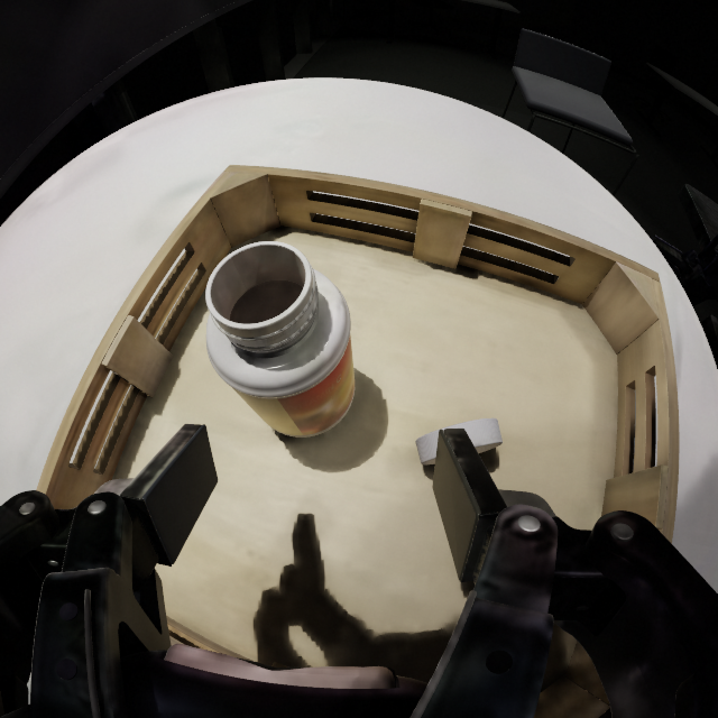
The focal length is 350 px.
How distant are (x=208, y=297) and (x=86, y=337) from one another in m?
0.194

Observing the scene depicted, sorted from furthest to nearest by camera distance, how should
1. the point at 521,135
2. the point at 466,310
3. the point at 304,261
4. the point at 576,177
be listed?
the point at 521,135 > the point at 576,177 > the point at 466,310 > the point at 304,261

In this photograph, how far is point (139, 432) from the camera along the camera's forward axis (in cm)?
18.0

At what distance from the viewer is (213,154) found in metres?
0.306

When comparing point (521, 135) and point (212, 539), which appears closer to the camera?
point (212, 539)

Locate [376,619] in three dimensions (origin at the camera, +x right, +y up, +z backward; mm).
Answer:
(8, -125, -138)

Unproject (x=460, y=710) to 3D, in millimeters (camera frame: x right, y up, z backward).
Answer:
(10, -34, -21)

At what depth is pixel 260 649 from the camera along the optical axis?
0.130 meters

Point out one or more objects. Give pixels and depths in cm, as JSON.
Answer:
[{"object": "bottle", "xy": [266, 343], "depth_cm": 10.6}, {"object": "seat", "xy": [579, 84], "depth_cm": 93.2}]

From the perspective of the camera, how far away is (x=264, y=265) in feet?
0.397

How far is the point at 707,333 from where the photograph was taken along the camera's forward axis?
28.8 centimetres

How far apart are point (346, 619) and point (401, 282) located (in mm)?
195

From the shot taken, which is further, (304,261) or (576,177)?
(576,177)

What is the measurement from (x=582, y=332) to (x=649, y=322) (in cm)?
4.9

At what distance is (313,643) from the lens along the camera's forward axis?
133 millimetres

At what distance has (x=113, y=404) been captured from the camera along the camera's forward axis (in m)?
0.161

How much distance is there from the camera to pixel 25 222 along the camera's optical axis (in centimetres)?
29.8

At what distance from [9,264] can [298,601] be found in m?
0.468
